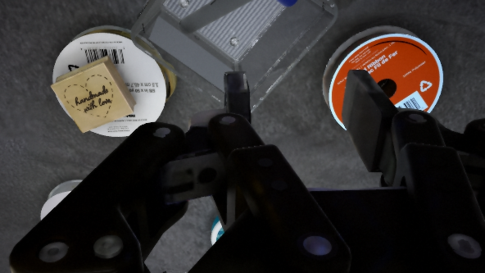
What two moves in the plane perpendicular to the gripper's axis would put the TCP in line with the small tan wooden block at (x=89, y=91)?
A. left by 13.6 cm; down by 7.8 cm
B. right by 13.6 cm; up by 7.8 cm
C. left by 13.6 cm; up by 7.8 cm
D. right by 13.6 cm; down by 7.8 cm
A
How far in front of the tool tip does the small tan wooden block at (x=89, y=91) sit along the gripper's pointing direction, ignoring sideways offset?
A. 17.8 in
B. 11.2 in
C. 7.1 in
C
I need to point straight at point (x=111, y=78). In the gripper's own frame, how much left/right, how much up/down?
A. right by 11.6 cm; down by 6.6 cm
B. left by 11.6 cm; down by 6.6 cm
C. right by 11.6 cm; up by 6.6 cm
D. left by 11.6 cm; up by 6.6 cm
B
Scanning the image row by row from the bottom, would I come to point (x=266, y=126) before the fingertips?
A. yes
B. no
A
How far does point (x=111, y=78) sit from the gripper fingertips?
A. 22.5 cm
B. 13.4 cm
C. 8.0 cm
A
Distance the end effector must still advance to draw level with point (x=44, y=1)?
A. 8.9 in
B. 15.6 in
A
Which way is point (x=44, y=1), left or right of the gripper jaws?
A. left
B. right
A
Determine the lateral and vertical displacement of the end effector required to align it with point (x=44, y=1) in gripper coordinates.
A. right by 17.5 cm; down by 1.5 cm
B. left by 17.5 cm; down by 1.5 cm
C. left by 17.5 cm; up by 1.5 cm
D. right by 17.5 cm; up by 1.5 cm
B
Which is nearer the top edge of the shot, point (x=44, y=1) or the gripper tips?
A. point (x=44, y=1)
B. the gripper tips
A
